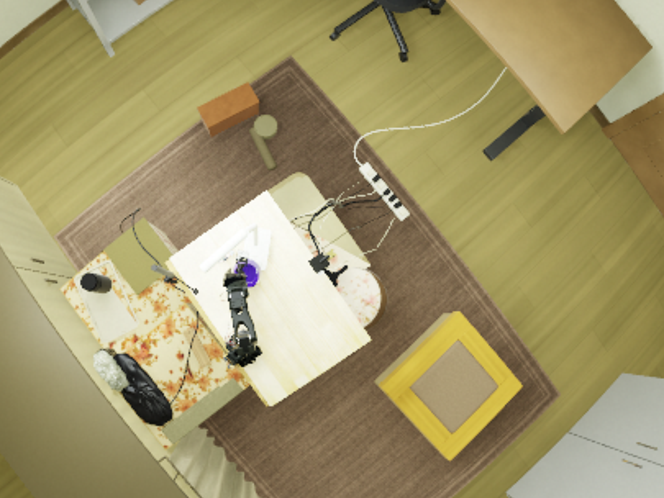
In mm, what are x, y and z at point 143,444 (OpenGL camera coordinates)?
(-591, -625, -1580)

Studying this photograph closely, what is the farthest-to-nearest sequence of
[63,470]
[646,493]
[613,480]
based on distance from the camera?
[613,480]
[646,493]
[63,470]

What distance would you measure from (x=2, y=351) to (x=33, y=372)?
134mm

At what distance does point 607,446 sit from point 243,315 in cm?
181.2

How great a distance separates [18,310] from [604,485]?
2342 mm

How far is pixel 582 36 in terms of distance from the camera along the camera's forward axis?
79.81 inches

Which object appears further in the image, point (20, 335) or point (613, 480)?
point (613, 480)

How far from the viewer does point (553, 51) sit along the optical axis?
1.99 metres

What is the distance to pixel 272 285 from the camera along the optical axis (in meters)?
1.75

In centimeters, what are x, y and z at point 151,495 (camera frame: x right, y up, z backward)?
(-56.4, -79.2, -154.9)

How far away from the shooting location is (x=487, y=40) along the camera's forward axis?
1.96m

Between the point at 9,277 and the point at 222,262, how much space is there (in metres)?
0.72

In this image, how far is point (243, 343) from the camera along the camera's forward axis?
1.47 metres

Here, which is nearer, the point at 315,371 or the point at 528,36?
the point at 315,371

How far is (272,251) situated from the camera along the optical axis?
1.76 meters

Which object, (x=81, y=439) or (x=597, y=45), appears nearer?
(x=81, y=439)

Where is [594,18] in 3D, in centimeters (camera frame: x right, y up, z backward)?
(115.9, 99.4, -205.1)

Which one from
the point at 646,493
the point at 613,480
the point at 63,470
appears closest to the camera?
the point at 63,470

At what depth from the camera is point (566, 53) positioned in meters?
2.00

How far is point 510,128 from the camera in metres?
2.68

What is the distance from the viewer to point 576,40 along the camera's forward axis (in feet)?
6.63

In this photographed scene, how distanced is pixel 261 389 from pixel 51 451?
733mm
